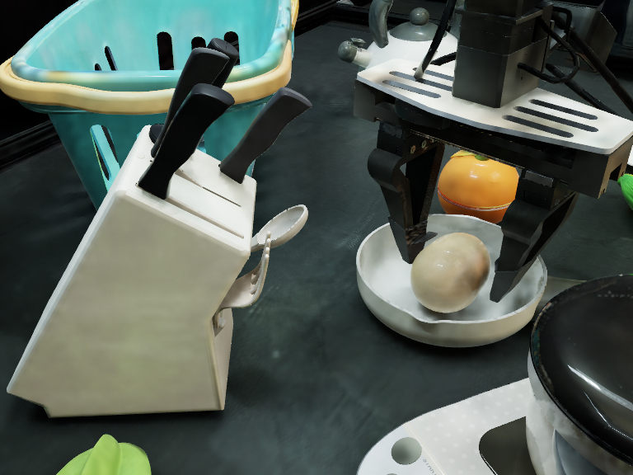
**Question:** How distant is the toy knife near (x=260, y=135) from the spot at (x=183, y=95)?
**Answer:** 0.046 meters

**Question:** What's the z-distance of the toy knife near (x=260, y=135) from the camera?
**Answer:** 0.335 meters

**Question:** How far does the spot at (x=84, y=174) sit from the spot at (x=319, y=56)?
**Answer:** 0.438 meters

